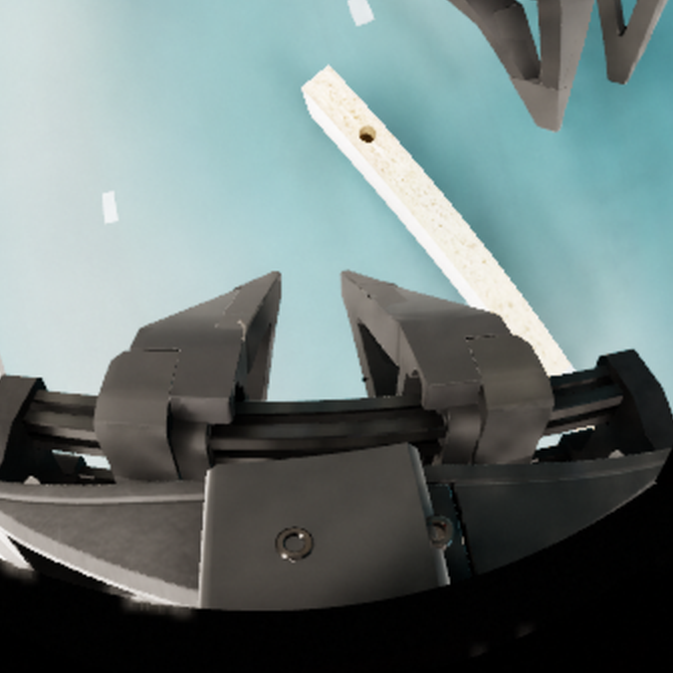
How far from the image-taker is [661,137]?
229 mm

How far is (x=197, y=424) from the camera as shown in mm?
85

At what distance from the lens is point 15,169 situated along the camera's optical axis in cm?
24.2

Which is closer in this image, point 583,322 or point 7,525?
point 7,525

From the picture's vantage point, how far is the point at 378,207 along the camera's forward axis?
0.244 m

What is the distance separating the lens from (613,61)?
183 millimetres

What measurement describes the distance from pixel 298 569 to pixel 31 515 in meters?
0.046

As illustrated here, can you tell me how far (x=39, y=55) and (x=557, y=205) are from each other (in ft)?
1.144

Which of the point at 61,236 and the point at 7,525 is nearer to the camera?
the point at 7,525

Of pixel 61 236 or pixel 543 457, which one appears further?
pixel 61 236

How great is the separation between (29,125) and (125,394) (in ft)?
0.872

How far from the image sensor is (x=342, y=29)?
219 mm

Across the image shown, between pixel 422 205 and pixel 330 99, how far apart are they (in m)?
0.061

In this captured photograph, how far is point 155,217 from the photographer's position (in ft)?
0.812

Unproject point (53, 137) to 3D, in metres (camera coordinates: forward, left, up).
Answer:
(0.236, 0.182, 0.119)

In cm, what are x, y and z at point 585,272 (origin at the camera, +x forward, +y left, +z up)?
(25.0, -15.0, 3.1)

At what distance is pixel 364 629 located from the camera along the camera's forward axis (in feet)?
0.061
